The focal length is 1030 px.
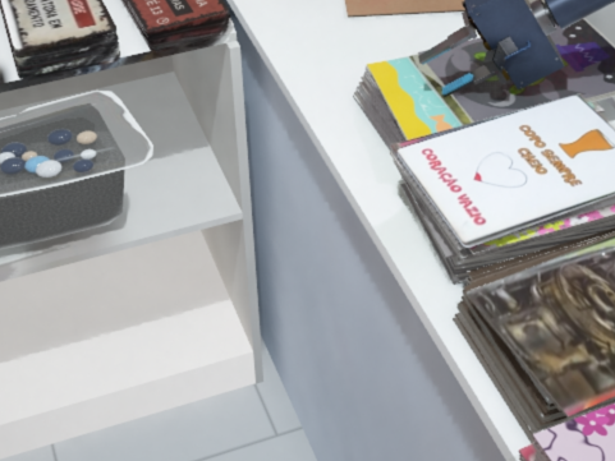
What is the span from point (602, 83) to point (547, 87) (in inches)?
3.27

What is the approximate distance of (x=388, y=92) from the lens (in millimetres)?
1568

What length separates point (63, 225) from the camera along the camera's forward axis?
2014mm

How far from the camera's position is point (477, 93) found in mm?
1549

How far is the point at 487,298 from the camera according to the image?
1247 millimetres

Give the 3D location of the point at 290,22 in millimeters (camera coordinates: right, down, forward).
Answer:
(-29, -370, 1833)

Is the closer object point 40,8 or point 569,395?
point 569,395

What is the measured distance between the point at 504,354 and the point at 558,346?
71 millimetres

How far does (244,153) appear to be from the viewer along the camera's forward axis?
80.18 inches

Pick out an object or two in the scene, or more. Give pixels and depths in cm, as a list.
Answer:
- white poster [563, 157]: 137.9 cm
- signs [79, 46]: 177.7 cm

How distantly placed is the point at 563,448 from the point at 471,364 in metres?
0.22

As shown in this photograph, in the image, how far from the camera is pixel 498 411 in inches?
47.84

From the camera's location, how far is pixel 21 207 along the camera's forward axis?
1944mm

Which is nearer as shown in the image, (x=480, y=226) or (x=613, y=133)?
(x=480, y=226)

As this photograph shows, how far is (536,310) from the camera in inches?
48.46

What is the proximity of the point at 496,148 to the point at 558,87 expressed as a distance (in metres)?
0.23

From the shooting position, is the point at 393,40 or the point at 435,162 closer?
the point at 435,162

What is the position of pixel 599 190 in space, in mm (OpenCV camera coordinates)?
(371, -51, 1330)
